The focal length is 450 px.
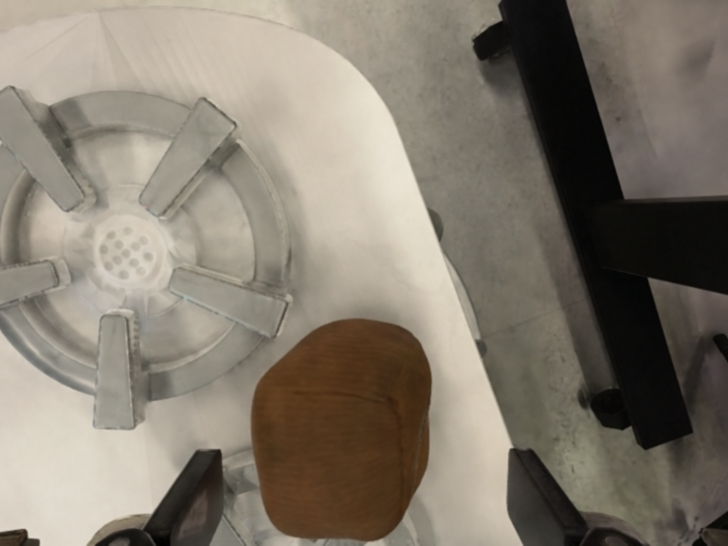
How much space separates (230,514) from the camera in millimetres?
195

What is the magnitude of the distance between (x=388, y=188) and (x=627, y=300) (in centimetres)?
50.5

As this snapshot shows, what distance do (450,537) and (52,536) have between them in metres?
0.19

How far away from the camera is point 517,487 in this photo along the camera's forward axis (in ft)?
0.42

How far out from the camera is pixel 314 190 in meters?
0.20

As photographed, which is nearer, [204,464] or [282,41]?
[204,464]

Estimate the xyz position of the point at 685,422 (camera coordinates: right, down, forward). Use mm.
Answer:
(429, 199, 604)

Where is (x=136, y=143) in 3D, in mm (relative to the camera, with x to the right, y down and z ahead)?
(-96, -55, 190)

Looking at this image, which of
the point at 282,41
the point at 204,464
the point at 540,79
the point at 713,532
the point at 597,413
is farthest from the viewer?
the point at 597,413

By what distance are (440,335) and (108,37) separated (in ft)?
0.62

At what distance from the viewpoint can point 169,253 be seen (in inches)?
7.42

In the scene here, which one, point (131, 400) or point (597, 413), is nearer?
point (131, 400)

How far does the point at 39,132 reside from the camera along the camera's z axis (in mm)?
167

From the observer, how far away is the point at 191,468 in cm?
12.2

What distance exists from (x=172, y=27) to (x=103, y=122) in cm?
4.8

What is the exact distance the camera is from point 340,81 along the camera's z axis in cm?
19.1

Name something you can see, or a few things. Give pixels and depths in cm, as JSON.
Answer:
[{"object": "brown toy", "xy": [343, 454], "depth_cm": 13.9}, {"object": "grey burner grate", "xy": [83, 264], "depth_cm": 18.8}]

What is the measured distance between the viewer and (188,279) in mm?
177
